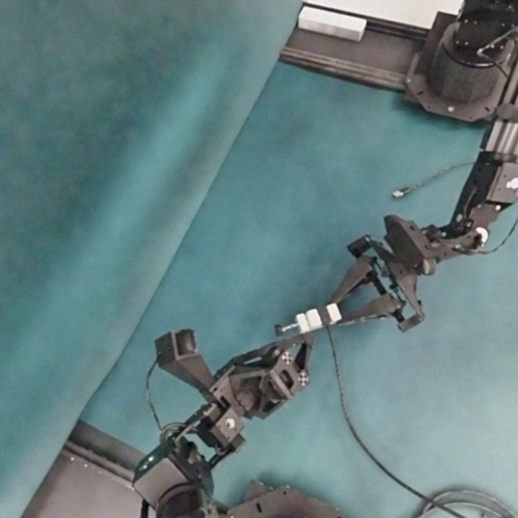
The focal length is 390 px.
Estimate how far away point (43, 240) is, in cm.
46.1
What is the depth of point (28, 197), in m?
0.422
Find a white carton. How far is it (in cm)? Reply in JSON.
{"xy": [311, 23], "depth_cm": 87.6}
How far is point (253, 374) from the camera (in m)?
0.431
